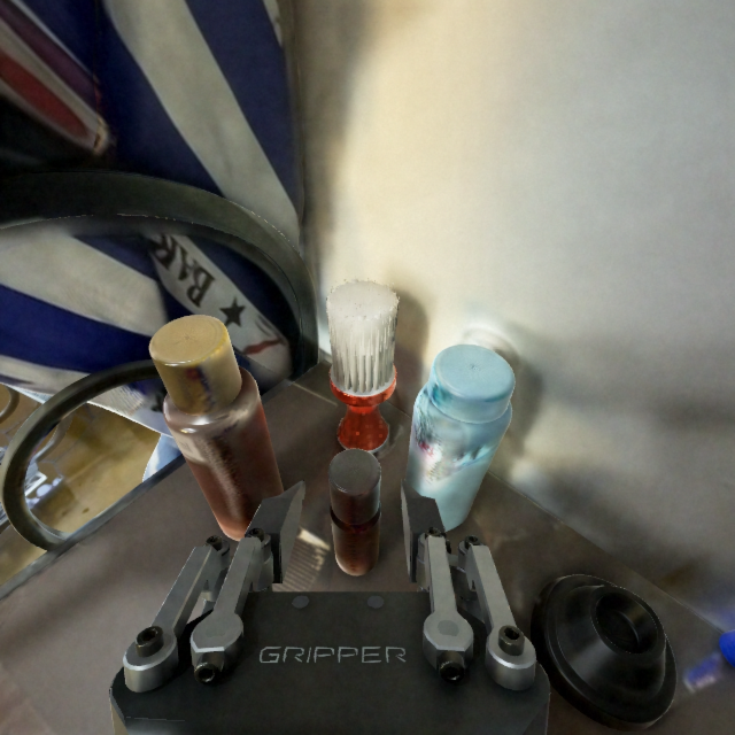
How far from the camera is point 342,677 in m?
0.08

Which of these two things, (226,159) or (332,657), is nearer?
(332,657)

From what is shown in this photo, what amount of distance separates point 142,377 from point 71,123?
160mm

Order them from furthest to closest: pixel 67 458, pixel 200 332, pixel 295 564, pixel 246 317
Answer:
pixel 67 458, pixel 246 317, pixel 295 564, pixel 200 332

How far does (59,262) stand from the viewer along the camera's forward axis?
8.76 inches

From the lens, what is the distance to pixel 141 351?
301mm

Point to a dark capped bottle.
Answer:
(357,540)

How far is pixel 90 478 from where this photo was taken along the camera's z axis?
1.27 m

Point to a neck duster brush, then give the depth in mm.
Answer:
(353, 374), 286 mm

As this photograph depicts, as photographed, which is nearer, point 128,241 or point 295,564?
point 128,241

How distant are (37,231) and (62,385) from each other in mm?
116

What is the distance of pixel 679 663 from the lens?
9.80 inches

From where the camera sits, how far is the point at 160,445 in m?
0.43

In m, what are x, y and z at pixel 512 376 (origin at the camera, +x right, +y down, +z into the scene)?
(0.076, 0.005, 0.208)

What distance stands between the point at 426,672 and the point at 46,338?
0.925ft

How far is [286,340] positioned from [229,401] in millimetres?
198

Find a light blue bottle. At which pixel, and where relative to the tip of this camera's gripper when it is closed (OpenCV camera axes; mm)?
(465,454), offset (64, -9, 26)

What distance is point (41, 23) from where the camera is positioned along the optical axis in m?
0.16

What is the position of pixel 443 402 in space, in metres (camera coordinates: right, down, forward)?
(0.040, 0.018, 0.209)

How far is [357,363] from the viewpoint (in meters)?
0.28
